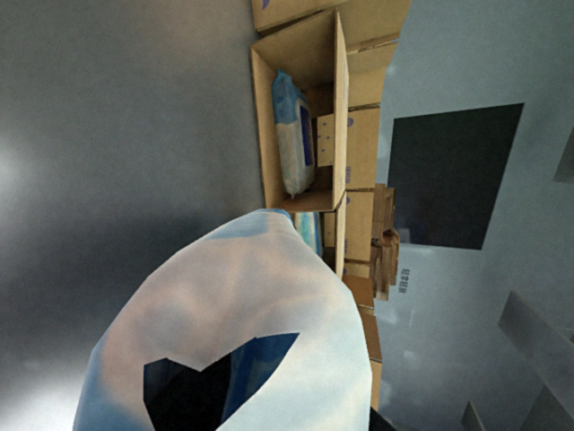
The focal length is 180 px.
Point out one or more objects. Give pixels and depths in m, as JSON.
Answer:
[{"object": "wipe pack", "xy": [293, 131], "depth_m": 0.233}, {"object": "brown cardboard box", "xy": [367, 57], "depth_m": 0.253}]

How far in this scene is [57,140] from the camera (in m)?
0.070

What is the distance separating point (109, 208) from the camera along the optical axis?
0.280 feet

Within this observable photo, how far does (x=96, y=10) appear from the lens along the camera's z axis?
7.8cm

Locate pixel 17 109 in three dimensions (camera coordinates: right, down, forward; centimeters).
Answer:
(-9.1, -3.6, 6.1)

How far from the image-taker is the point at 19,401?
0.211 feet

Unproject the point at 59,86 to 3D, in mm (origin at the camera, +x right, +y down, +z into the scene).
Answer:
(-87, -49, 69)

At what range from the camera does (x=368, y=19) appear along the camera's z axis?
0.186m

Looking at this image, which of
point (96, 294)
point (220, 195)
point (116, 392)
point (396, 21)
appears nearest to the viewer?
point (116, 392)

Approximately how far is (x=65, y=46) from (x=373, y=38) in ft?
0.943

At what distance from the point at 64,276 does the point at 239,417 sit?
0.348 ft

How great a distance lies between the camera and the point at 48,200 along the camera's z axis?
68 millimetres

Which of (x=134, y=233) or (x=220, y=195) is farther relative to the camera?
(x=220, y=195)

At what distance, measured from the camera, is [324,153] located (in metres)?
0.444

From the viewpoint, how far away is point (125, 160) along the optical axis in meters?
0.090

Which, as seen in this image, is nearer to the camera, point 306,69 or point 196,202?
point 196,202

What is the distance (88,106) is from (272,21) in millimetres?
194

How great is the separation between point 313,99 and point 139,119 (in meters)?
0.277
